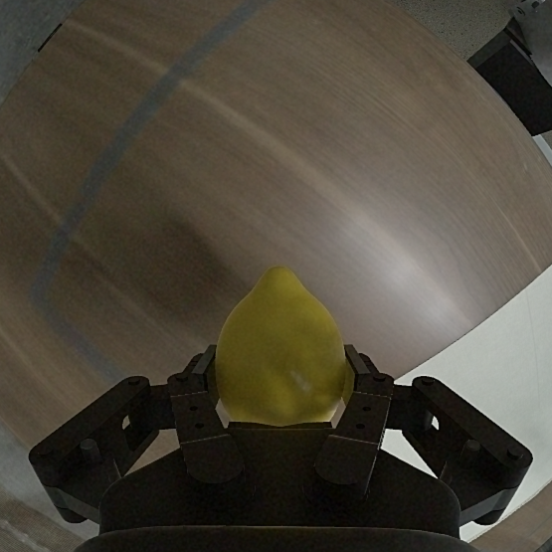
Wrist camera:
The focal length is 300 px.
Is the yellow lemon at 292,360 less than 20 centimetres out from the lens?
yes
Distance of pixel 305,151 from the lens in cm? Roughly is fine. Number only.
22
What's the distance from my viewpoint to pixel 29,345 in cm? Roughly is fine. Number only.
25
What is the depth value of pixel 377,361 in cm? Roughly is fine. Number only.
25
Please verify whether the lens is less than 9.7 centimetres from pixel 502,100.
no
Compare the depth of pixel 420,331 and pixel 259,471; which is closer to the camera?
pixel 259,471
